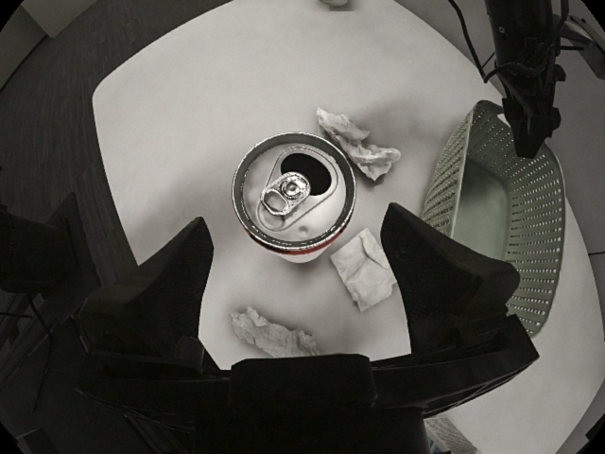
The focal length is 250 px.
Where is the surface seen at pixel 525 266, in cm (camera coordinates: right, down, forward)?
(25.3, 4.5, 19.9)

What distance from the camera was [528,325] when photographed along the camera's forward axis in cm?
15.3

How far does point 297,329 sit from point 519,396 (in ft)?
1.20

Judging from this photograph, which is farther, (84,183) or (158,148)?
(84,183)

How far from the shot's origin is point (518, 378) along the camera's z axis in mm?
211

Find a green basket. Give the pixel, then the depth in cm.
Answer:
[471, 196], 25.1 cm

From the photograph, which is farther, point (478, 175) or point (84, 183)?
point (84, 183)

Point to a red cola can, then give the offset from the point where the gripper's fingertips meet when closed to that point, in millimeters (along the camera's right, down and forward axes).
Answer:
(283, 199), offset (-5, -10, -19)

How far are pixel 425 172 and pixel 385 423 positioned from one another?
0.920 ft

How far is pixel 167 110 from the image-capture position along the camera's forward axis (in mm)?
279

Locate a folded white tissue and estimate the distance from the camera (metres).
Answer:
[359,276], 0.233 metres

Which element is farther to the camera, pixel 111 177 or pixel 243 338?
pixel 111 177

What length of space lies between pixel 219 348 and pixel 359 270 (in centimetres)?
16.6

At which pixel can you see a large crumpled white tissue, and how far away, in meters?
(271, 335), 0.217 meters

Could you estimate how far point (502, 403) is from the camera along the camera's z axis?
205 millimetres

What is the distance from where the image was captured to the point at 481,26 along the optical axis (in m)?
0.23

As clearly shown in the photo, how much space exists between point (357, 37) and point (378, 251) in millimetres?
325

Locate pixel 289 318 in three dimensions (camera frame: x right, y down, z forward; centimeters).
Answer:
(-1.3, 9.1, 23.5)

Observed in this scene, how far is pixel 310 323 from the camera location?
0.23 meters

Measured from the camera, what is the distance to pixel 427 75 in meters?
0.29

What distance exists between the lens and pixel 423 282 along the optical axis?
0.08 m
